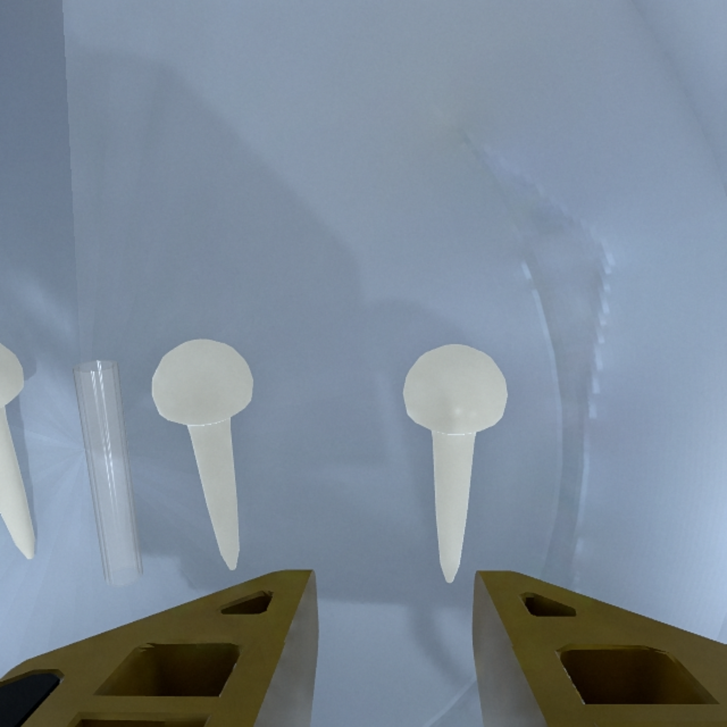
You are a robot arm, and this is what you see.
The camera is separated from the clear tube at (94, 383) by one hundred thirteen millimetres.
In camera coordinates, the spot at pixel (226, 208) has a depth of one hundred nine millimetres.
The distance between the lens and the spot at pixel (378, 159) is one hundred four millimetres.
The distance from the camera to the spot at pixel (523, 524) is one hundred nineteen millimetres.
